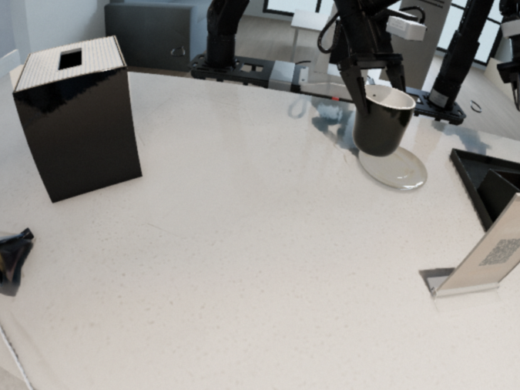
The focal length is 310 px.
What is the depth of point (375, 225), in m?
0.372
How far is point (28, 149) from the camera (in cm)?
34.3
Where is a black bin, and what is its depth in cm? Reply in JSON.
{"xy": [75, 149], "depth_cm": 27.9}
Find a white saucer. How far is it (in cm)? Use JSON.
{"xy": [414, 173], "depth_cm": 46.5}
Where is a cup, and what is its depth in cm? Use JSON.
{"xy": [390, 119], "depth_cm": 41.9}
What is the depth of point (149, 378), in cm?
18.1
